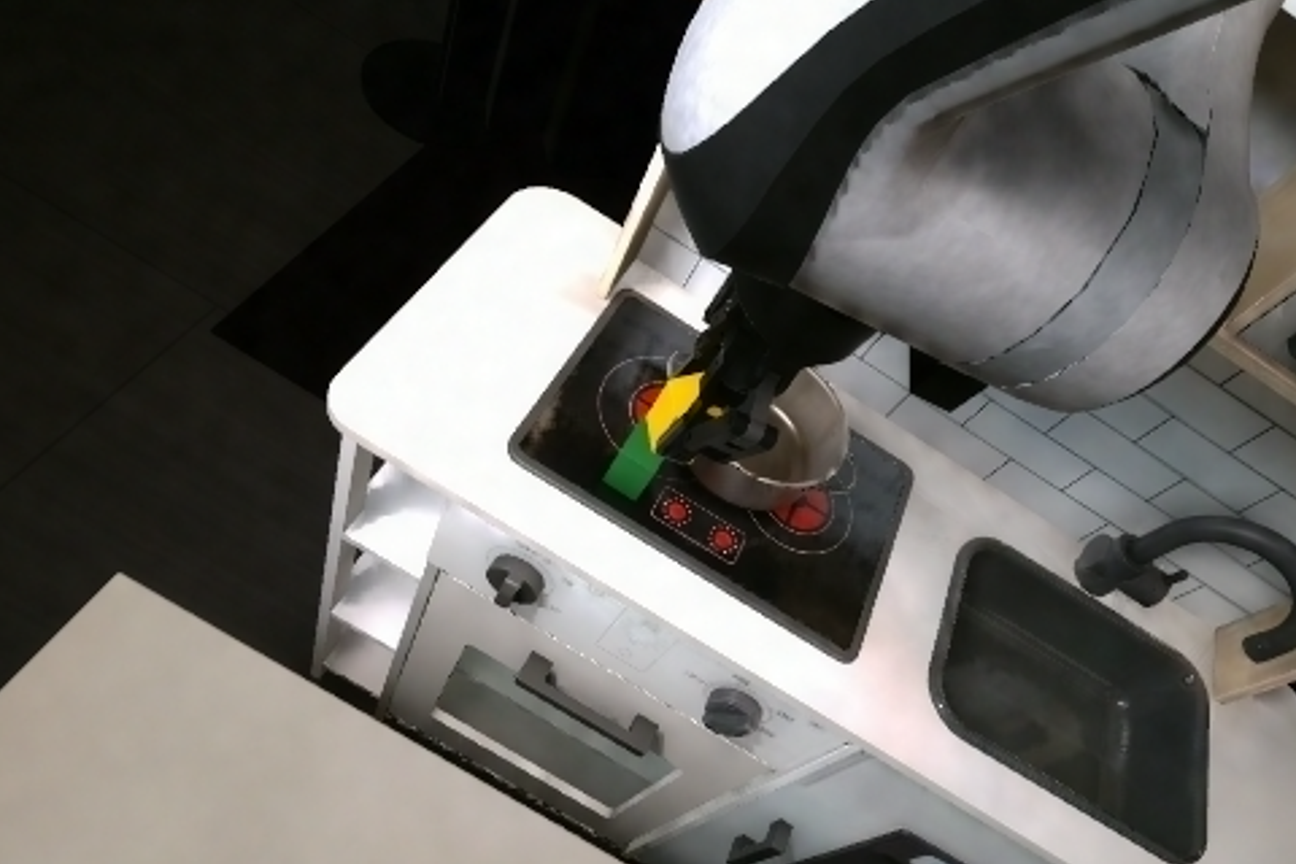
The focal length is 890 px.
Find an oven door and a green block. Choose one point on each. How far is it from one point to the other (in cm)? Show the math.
Oven door: at (522, 738), depth ≈ 89.3 cm
Green block: at (633, 454), depth ≈ 57.3 cm
Offset across the image ≈ 29.5 cm
Depth offset = 89.3 - 57.3 = 32.0 cm
Distance = √(offset across the image² + depth offset²) = √(29.5² + 32.0²) = 43.5 cm
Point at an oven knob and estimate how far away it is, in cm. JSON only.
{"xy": [719, 716], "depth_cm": 62.8}
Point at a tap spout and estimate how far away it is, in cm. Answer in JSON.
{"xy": [1275, 554], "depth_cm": 62.2}
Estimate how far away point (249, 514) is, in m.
1.072
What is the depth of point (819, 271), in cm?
24.3
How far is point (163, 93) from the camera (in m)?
1.327
